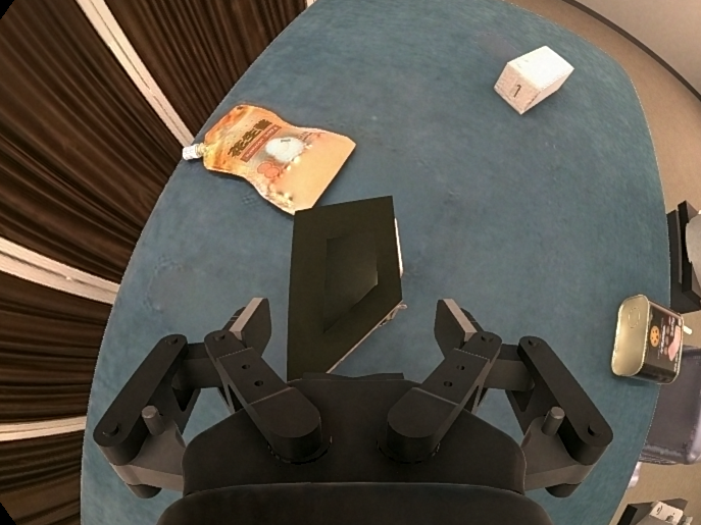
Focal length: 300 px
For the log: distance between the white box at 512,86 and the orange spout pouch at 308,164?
Around 29.6 cm
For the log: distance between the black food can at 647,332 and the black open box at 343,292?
Around 32.8 cm
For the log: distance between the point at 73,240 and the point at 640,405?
Around 109.2 cm
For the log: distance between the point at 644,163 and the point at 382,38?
Around 49.2 cm
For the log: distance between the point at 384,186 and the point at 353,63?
Around 21.1 cm
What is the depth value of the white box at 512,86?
Around 31.2 cm
